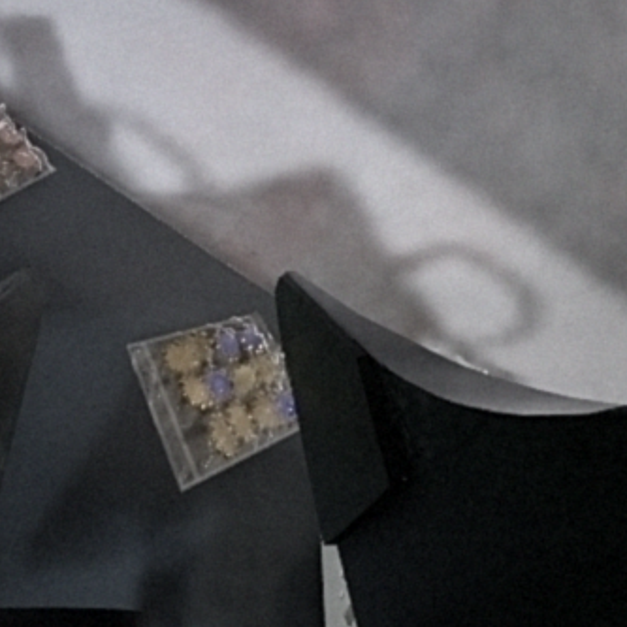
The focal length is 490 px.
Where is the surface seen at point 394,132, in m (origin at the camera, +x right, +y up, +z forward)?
(0.036, 0.091, 0.240)

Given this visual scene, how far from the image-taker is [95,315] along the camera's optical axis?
0.210 meters

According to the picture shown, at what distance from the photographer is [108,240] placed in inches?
9.19

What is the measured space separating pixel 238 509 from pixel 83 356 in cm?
8.6

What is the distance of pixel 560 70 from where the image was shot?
0.720ft

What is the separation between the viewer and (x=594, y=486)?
5.7cm

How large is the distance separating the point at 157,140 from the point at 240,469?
0.537 ft

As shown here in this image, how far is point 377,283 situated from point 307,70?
0.136 m

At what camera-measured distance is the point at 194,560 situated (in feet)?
0.657

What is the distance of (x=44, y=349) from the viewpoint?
0.186 metres

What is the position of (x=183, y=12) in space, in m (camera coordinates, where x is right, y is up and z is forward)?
(-0.059, 0.141, 0.193)

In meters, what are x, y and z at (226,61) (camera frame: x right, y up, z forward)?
(-0.041, 0.123, 0.211)

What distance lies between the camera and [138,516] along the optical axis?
0.190m

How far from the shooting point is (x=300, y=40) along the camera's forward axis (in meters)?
0.205

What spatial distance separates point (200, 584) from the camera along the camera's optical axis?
198 mm
